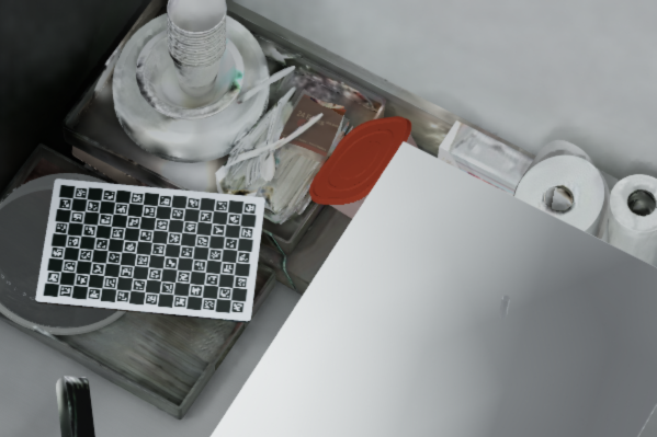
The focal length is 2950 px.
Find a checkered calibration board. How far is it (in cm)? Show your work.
Pixel: (98, 223)
Edges: (45, 240), (257, 260)
Apparent size = sqrt((257 - 45)^2 + (260 - 240)^2) = 213 px
Real size: about 30.0 cm
Distance = focal length * real size / apparent size = 2950 * 30.0 / 213 = 415.5 cm
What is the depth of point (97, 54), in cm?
435.0
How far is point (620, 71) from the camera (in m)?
3.931
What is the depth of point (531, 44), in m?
3.998
